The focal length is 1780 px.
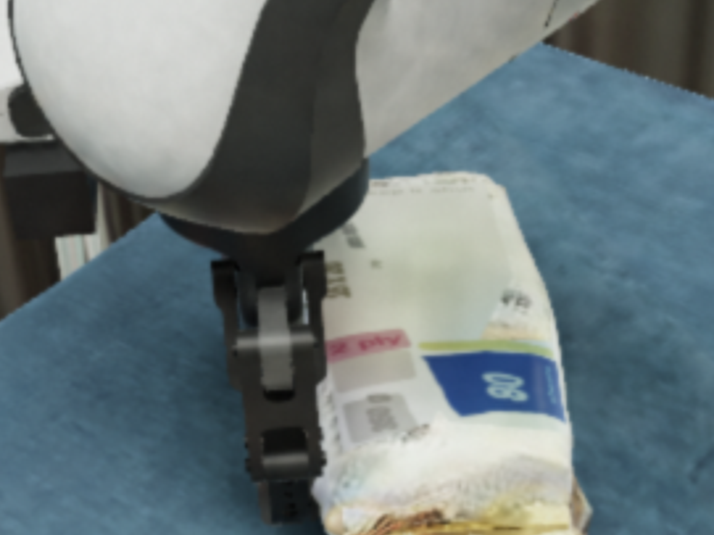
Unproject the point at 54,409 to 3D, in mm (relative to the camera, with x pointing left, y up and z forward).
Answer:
(121, -57, 709)

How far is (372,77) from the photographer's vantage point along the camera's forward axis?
0.391 m

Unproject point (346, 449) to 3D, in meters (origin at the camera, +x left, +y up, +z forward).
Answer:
(0.004, -0.064, 0.624)

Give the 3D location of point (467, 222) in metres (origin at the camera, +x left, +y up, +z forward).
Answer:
(-0.044, 0.018, 0.712)

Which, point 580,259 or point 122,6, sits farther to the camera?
point 580,259

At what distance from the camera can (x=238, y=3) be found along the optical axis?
14.23 inches

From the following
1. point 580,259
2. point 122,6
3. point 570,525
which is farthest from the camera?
point 580,259

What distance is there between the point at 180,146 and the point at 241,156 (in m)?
0.014

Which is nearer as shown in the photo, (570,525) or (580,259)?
(570,525)

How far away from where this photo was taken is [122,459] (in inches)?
26.99

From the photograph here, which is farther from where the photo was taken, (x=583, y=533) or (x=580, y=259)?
(x=580, y=259)

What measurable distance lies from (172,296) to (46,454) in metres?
0.103

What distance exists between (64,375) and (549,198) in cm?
23.6

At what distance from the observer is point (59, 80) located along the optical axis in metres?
0.398

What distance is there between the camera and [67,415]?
2.317 ft

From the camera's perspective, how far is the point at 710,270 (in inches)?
30.14

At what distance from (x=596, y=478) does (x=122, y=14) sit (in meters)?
0.352

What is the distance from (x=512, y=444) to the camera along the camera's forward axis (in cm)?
61.4

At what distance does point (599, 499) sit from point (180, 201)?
30.8 centimetres

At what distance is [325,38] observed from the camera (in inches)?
14.15

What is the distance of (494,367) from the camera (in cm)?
64.3

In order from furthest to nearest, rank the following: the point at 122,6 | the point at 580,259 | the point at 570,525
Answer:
the point at 580,259 > the point at 570,525 > the point at 122,6

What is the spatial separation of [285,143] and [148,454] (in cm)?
32.7
